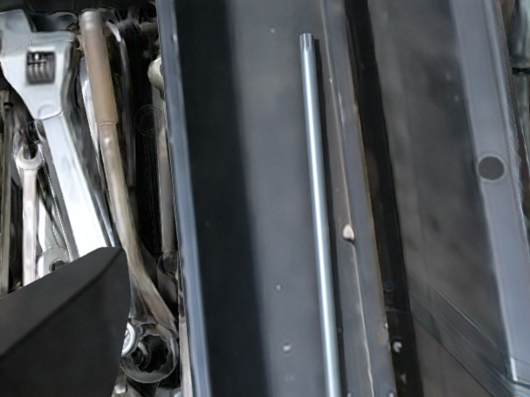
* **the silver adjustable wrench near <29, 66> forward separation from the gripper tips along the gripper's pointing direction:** 35 centimetres
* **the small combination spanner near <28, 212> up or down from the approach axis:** down
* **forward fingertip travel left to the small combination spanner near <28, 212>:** 30 centimetres
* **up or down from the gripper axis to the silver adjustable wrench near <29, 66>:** down
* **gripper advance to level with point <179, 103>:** 23 centimetres
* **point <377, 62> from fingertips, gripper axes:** 5 centimetres to the right, 2 centimetres down, 28 centimetres forward
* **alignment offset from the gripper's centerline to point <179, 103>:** 6 centimetres to the left, 3 centimetres down
